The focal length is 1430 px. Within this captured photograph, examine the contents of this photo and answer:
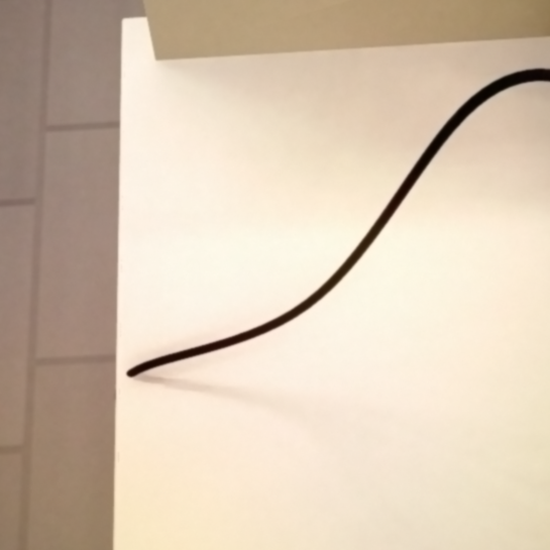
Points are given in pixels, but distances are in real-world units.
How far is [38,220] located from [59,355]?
175mm

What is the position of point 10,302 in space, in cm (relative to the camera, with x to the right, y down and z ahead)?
(-29.4, 3.0, 159.4)

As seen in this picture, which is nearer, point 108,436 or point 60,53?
point 108,436

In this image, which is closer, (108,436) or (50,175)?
(108,436)

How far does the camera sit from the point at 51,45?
69.28 inches

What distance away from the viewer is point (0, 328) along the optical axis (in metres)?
1.58

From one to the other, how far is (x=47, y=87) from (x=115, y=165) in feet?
0.47

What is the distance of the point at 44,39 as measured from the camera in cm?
176.5

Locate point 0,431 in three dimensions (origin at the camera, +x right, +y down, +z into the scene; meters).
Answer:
(-0.291, 0.166, 1.521)

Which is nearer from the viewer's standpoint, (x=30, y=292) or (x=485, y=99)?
(x=485, y=99)

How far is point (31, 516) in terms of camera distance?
1.48 m

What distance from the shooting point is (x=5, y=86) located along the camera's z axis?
1734 mm

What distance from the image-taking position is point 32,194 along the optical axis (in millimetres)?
1660

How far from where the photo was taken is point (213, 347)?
0.70 m

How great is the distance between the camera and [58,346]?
1.56m

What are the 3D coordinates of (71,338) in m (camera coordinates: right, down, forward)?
(-0.223, 0.070, 1.569)

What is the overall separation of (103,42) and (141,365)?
3.610 feet

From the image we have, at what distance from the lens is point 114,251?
63.70 inches

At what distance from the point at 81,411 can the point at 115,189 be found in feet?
0.91

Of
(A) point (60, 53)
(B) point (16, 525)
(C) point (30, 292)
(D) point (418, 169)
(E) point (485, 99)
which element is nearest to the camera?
(E) point (485, 99)

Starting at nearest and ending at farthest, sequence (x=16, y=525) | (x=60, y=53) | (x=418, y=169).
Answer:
(x=418, y=169)
(x=16, y=525)
(x=60, y=53)

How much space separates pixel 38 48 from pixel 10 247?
28.0 cm

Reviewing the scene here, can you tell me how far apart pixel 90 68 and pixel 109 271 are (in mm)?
285
